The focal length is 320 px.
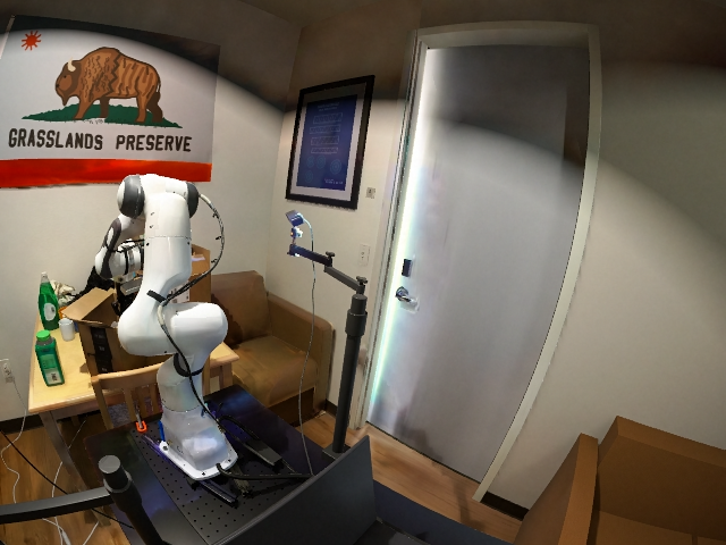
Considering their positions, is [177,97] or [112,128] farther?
[177,97]

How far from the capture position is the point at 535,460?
1.194 meters

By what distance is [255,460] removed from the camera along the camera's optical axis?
70.5 cm

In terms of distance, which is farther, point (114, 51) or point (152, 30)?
point (152, 30)

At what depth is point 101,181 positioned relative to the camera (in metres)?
1.245

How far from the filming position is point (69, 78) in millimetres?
896

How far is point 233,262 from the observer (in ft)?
6.900

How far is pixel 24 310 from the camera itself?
1.003 meters

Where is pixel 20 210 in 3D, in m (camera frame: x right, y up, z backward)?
(-1.743, 0.315, -0.907)

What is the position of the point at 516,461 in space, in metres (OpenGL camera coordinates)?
(0.768, -0.944, -1.258)

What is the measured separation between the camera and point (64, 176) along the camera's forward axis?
1.060 meters

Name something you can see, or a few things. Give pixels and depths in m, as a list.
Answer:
- container (51,376): 0.674 m
- green dish soap bottle (48,318): 0.945 m

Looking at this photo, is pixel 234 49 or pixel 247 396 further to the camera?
pixel 234 49

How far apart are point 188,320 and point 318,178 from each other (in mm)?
1470

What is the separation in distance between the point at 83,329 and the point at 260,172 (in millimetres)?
1613

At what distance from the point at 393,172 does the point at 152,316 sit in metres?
1.309

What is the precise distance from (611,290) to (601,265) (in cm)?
10.9

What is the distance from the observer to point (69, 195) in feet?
3.694
